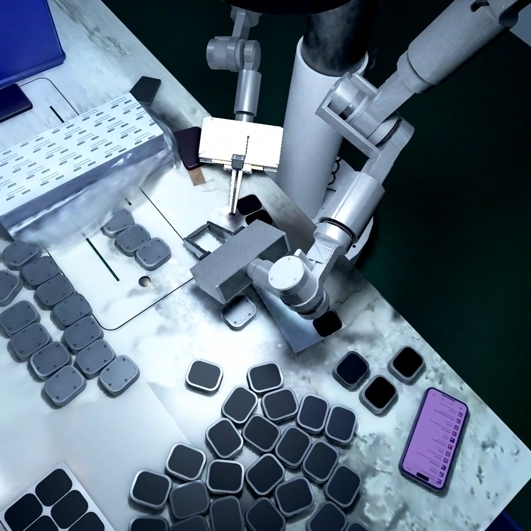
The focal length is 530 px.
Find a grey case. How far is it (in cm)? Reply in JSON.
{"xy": [125, 239], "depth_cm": 103.8}
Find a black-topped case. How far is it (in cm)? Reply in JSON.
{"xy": [293, 446], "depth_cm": 88.8}
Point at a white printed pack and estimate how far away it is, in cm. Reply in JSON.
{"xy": [99, 178], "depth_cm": 105.5}
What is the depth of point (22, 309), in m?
0.956
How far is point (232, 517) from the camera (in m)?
0.832
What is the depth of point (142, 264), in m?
1.021
